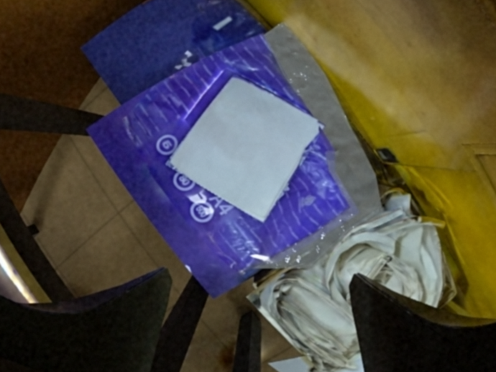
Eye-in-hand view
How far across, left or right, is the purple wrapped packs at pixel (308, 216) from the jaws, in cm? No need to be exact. 7 cm right.
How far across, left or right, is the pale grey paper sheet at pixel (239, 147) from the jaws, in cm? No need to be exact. 5 cm left.
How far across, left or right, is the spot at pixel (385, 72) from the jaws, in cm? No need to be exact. 15 cm right.
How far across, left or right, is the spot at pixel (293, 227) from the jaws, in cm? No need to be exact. 5 cm right.
